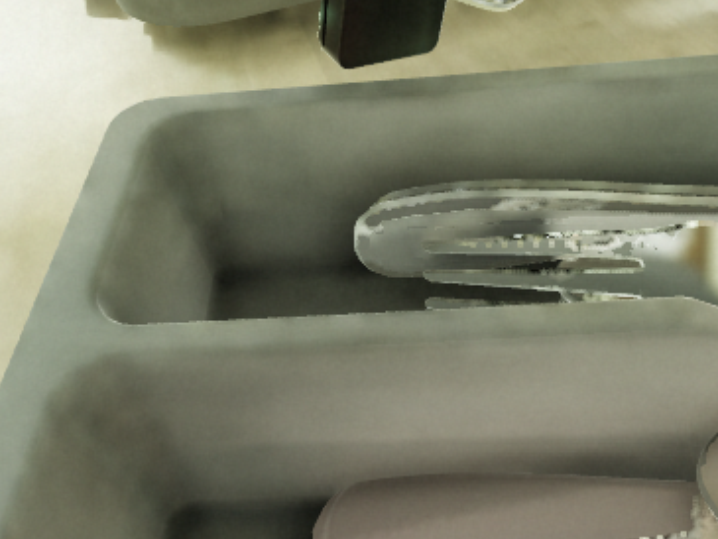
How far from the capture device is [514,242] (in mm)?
129

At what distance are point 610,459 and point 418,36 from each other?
78 mm

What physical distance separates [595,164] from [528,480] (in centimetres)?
6.7

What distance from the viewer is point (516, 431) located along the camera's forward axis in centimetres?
10.5

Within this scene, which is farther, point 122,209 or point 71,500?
point 122,209

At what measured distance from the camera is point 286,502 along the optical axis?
12.0 centimetres

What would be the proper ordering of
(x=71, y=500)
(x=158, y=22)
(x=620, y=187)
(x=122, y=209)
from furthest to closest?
(x=158, y=22) → (x=620, y=187) → (x=122, y=209) → (x=71, y=500)

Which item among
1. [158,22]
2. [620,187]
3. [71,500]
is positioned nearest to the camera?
[71,500]

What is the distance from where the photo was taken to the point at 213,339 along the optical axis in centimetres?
9.5

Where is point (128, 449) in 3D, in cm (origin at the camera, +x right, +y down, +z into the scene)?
(-3.5, 2.8, 10.5)

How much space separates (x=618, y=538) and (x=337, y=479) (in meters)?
0.045

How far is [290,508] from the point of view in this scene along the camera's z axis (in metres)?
0.120

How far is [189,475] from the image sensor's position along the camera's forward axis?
115 mm

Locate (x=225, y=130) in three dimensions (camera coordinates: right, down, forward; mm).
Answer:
(-27, -27, 135)

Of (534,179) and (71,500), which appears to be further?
(534,179)

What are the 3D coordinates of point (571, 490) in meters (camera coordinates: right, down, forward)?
(0.033, 0.034, 0.105)

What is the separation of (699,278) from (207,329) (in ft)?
0.270

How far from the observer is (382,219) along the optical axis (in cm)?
13.7

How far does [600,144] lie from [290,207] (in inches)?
2.58

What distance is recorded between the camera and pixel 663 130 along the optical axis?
0.442 feet

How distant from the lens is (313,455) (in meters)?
0.110

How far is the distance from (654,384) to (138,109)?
0.105 m

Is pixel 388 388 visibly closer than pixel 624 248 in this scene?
Yes
